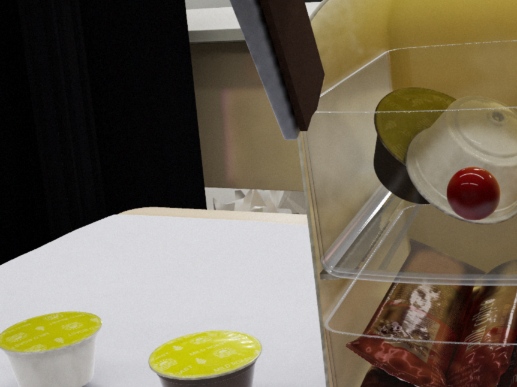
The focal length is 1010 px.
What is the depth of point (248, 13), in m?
0.243
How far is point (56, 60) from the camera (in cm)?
185.5
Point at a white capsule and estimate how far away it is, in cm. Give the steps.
Position in the image: (58, 341)
Edge pixels: (5, 354), (95, 354)
Span in pixels = 95 − 5 = 90 px
Real span ≈ 4.4 cm
Distance = focal length × real span / span in pixels = 1010 × 4.4 / 90 = 49.4 cm
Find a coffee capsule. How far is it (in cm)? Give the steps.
Position in the image: (210, 381)
Edge pixels: (152, 370), (254, 370)
Span in pixels = 254 − 152 = 102 px
Real span ≈ 4.6 cm
Distance = focal length × real span / span in pixels = 1010 × 4.6 / 102 = 45.5 cm
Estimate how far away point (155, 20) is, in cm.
208.2
